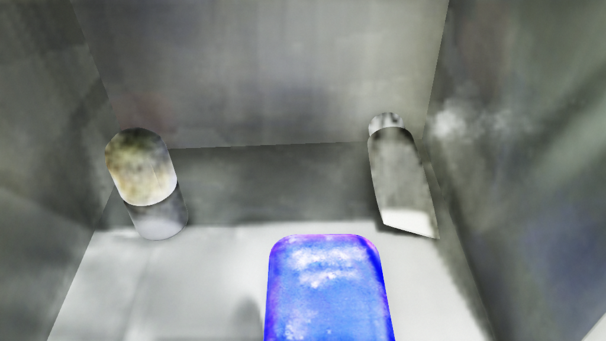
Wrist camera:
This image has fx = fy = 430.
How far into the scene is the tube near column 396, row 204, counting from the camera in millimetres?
About 263 mm.
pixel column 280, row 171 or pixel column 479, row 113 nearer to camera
Pixel column 479, row 113 is the nearer one.
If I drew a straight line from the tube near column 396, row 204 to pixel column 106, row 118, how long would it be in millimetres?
Roughly 210 mm.
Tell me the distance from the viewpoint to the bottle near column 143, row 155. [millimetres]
Depth: 231 mm.
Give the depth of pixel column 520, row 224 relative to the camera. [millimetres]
Somewhere near 188 mm.
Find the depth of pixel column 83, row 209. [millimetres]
The camera is 268 mm from pixel column 83, row 209.
